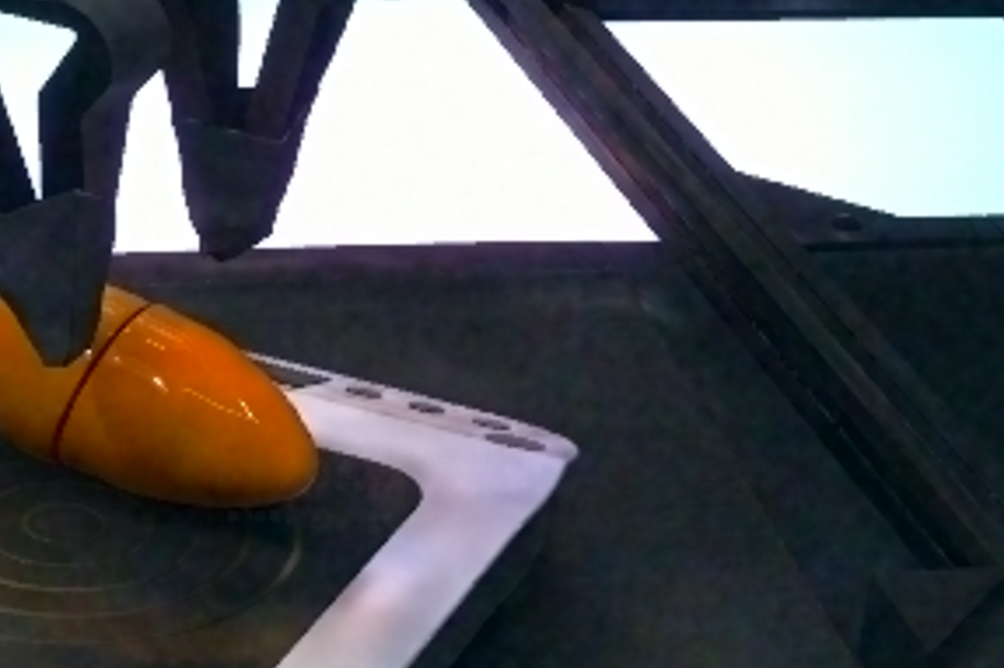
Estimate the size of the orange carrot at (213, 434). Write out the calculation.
True size ≈ 4.7 cm
Endpoints: (91, 373), (311, 483)
Apparent size = √((311 - 91)² + (483 - 373)²) = 246 px
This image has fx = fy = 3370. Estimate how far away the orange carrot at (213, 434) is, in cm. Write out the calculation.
Distance = focal length × true size / apparent size = 3370 × 4.7 / 246 = 64.4 cm
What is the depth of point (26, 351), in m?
0.647
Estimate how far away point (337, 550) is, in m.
0.644
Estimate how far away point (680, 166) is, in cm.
88.5
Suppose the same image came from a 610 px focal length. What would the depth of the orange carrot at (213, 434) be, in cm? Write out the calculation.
Distance = focal length × true size / apparent size = 610 × 4.7 / 246 = 11.7 cm
